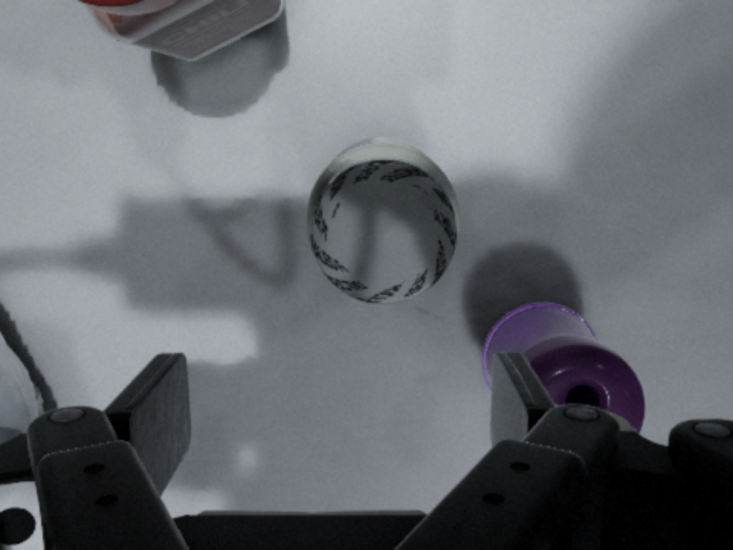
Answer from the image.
Depth comparison between the spot at x=724, y=306 and the spot at x=55, y=524: which is farther?
spot at x=724, y=306
Find the depth of the spot at x=60, y=66. Use mm.
270
Could you estimate how far the spot at x=385, y=242 is from the camera? Use mm.
197
Along the viewing direction, how far away is the spot at x=310, y=168? Use mm.
277
Depth-wise, which is further back, the spot at x=374, y=547 or the spot at x=322, y=300?
spot at x=322, y=300
Please estimate how far the spot at x=374, y=547 lies from the spot at x=310, y=168. Use mm.
207
